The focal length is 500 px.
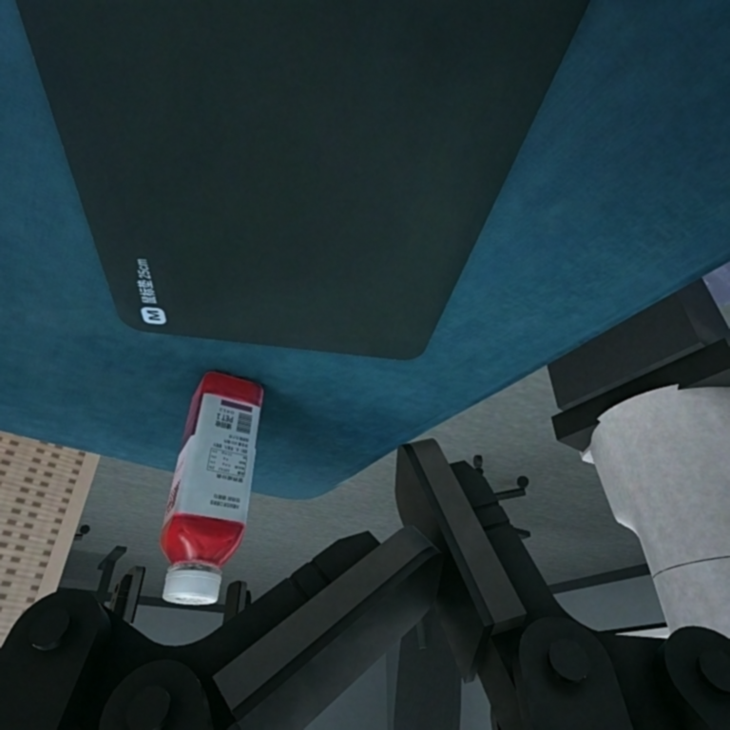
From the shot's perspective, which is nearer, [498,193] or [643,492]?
[498,193]

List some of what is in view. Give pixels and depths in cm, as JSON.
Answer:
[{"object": "red drink bottle", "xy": [210, 462], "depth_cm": 40.6}]

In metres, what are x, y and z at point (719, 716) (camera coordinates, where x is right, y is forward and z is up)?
(0.043, 0.061, -0.043)

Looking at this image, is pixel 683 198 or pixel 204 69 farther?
pixel 683 198

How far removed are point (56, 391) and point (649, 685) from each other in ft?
1.753

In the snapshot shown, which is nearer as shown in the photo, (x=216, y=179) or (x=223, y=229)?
(x=216, y=179)

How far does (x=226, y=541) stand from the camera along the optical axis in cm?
38.3

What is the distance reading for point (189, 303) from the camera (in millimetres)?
378

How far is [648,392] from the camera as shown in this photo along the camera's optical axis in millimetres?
446

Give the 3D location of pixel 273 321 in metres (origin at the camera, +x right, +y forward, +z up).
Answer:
(-0.072, 0.395, 0.034)

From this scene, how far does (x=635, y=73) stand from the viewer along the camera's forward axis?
246 mm

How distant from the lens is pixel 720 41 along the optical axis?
0.234 metres

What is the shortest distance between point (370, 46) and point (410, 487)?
0.720 feet

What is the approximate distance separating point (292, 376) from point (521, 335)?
0.673 ft

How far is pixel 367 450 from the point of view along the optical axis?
0.591 metres

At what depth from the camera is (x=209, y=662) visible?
0.231ft

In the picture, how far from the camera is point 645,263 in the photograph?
349 millimetres

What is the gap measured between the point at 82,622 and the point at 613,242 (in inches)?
13.90
